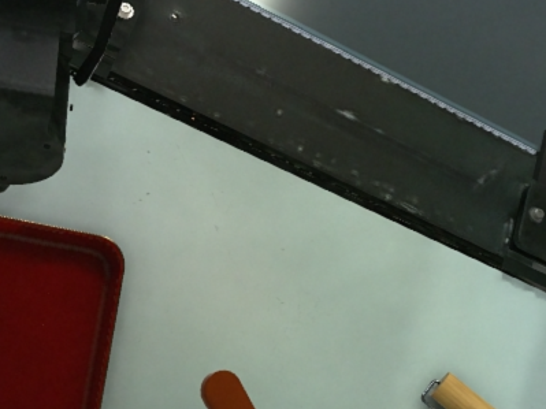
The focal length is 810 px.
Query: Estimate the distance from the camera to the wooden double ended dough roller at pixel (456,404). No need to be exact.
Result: About 71 cm.
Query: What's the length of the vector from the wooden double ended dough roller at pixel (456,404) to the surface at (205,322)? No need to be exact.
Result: About 23 cm.
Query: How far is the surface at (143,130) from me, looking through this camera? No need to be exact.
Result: About 71 cm.
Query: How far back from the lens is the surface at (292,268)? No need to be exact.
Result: About 72 cm.
